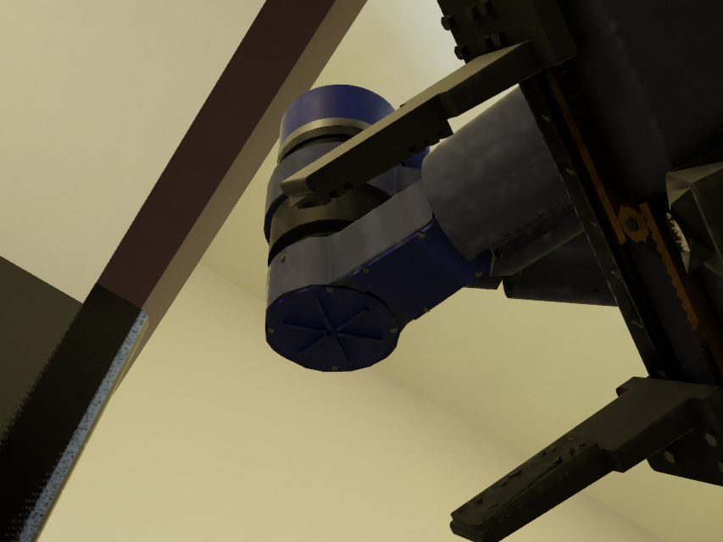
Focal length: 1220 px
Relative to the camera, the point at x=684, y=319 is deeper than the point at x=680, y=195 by 0.048 m.
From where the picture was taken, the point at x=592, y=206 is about 0.311 m away.
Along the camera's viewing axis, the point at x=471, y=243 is 0.499 m out.
